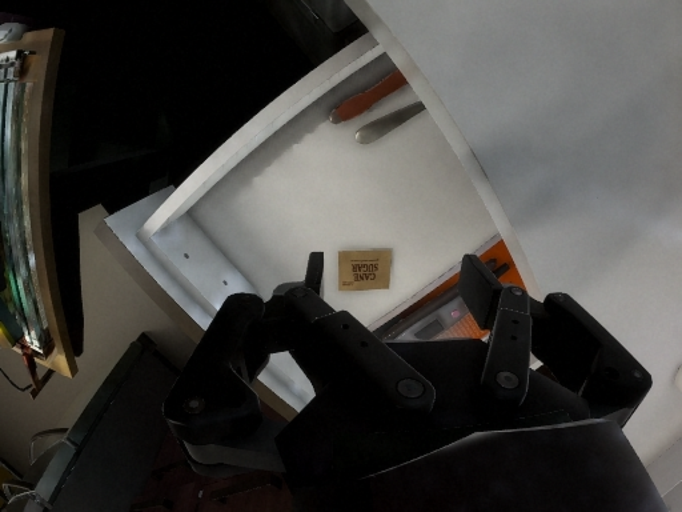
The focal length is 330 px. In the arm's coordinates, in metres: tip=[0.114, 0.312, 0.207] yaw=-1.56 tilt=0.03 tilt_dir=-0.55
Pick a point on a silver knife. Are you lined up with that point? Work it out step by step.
Silver knife: pixel (361, 135)
Where the gripper would land: (361, 188)
Gap right in the image ≈ -0.002 m
Gap up in the image ≈ 0.057 m
Image right, in the arm's axes = (cos(yaw), sin(yaw)) = (cos(-1.56), sin(-1.56)) = (0.011, -1.000)
Image up, in the arm's axes = (-sin(yaw), cos(yaw)) = (1.000, 0.011)
Move = gap right × image right + gap up × image up = -0.002 × (0.011, -1.000) + 0.057 × (1.000, 0.011) = (0.057, 0.003) m
New position = tip + move = (0.114, 0.312) + (0.057, 0.003) = (0.171, 0.315) m
Distance to move = √(0.057² + 0.003²) = 0.057 m
Lined up (within 0.02 m)? 0.057 ≥ 0.02, so no
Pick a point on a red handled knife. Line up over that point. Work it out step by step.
Red handled knife: pixel (350, 107)
Where the gripper would land: (361, 188)
Gap right in the image ≈ -0.014 m
Gap up in the image ≈ 0.085 m
Image right, in the arm's axes = (cos(yaw), sin(yaw)) = (cos(-1.56), sin(-1.56)) = (0.011, -1.000)
Image up, in the arm's axes = (-sin(yaw), cos(yaw)) = (1.000, 0.011)
Move = gap right × image right + gap up × image up = -0.014 × (0.011, -1.000) + 0.085 × (1.000, 0.011) = (0.085, 0.015) m
New position = tip + move = (0.114, 0.312) + (0.085, 0.015) = (0.199, 0.327) m
Distance to move = √(0.085² + 0.015²) = 0.086 m
Lined up before the move (within 0.02 m)? 0.086 ≥ 0.02, so no
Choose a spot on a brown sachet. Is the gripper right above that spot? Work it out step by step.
Brown sachet: pixel (362, 278)
Where the gripper would land: (361, 188)
Gap right in the image ≈ 0.006 m
Gap up in the image ≈ -0.102 m
Image right, in the arm's axes = (cos(yaw), sin(yaw)) = (cos(-1.56), sin(-1.56)) = (0.011, -1.000)
Image up, in the arm's axes = (-sin(yaw), cos(yaw)) = (1.000, 0.011)
Move = gap right × image right + gap up × image up = 0.006 × (0.011, -1.000) + (-0.102) × (1.000, 0.011) = (-0.102, -0.007) m
New position = tip + move = (0.114, 0.312) + (-0.102, -0.007) = (0.012, 0.305) m
Distance to move = √((-0.102)² + (-0.007)²) = 0.102 m
Lined up (within 0.02 m)? 0.102 ≥ 0.02, so no
